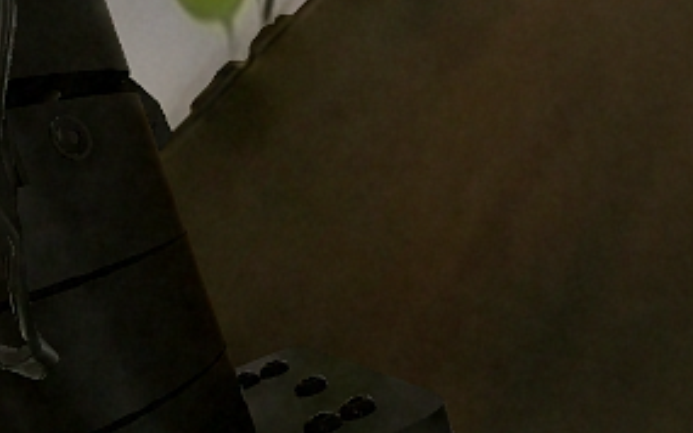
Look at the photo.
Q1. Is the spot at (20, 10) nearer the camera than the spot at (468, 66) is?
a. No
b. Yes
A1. b. Yes

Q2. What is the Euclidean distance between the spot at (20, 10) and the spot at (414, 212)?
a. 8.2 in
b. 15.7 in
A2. a. 8.2 in

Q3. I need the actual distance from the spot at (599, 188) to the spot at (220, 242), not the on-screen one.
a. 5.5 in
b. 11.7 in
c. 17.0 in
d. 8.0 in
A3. a. 5.5 in

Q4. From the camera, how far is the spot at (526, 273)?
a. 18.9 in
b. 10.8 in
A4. b. 10.8 in

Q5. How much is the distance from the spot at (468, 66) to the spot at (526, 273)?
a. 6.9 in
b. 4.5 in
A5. b. 4.5 in

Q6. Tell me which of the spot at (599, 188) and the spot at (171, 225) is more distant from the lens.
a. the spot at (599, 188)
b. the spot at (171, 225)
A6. a. the spot at (599, 188)

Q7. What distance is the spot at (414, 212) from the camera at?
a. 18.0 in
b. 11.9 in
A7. b. 11.9 in

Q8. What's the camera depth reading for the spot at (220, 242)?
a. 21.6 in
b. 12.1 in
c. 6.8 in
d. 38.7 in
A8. b. 12.1 in

